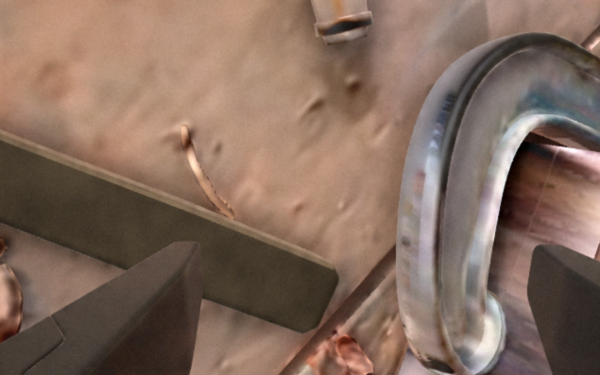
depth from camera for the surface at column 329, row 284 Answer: approximately 249 millimetres
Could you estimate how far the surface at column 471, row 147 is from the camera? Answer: approximately 263 millimetres
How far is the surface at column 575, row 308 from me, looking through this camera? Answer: approximately 94 millimetres
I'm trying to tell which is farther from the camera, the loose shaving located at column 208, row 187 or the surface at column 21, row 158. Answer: the loose shaving located at column 208, row 187
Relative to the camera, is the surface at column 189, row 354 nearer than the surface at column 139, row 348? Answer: no
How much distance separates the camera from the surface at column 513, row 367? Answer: approximately 249 millimetres
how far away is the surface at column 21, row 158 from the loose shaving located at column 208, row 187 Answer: approximately 70 millimetres
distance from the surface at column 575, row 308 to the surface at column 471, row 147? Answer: approximately 174 millimetres
